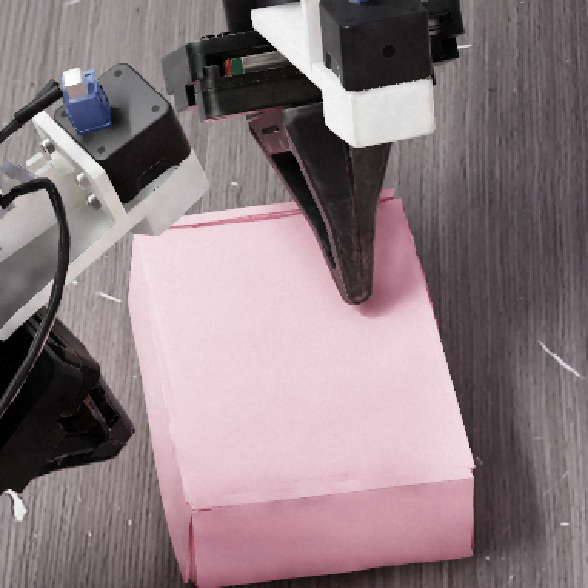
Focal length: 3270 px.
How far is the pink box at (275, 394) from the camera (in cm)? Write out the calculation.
Actual size ≈ 11.0 cm
Endpoints: (148, 416), (447, 365)
Size in the image = √((447 - 148)² + (416 - 365)²) = 303 px
Distance = focal length · actual size / size in the image = 3270 · 11.0 / 303 = 118.7 cm
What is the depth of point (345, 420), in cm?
115.9
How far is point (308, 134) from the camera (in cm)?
116.1
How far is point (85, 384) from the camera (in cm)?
105.2
